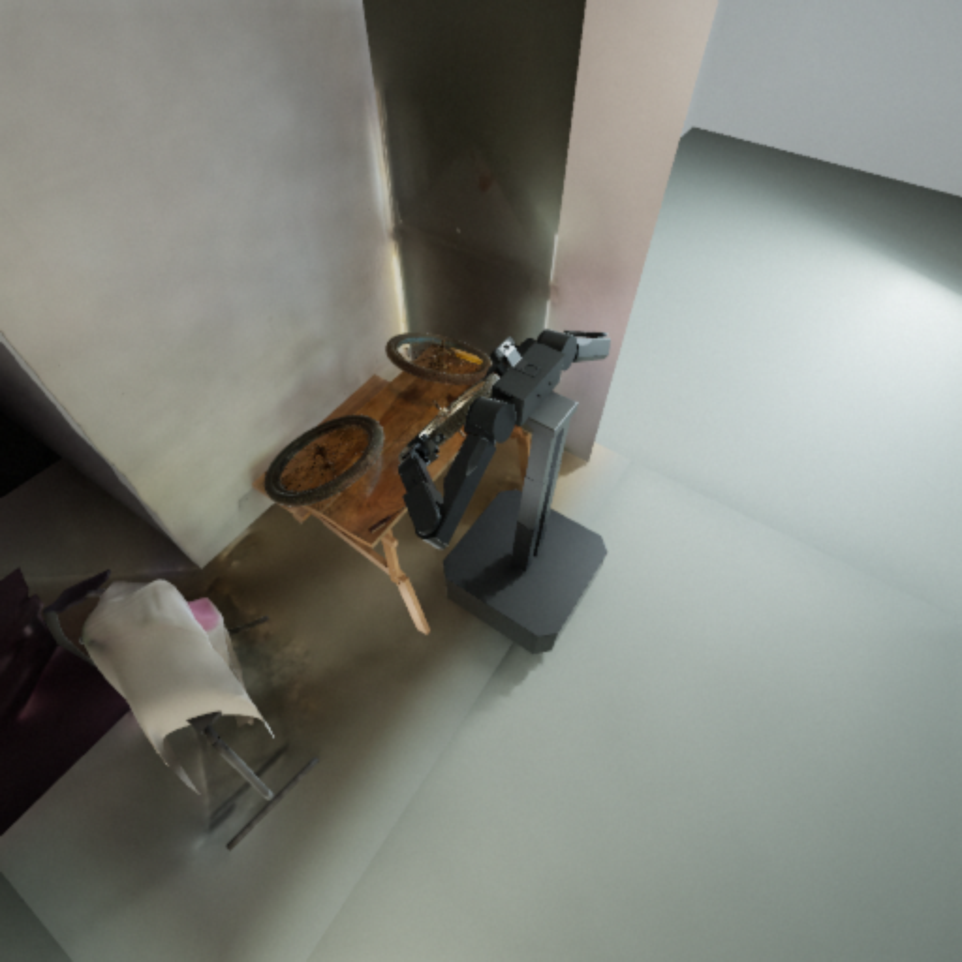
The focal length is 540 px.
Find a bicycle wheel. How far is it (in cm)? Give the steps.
Location: (275, 483)
Edges: (265, 490), (383, 431)
Apparent size = √((383 − 265)² + (490 − 431)²) = 132 px
Physical size ≈ 49.6 cm
Depth = focal length × physical size / apparent size = 540 × 49.6 / 132 = 202.9 cm
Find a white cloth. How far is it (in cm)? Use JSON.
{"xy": [190, 675], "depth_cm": 163.1}
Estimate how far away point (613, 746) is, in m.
2.242
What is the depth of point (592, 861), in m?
2.004
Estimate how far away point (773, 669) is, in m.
2.456
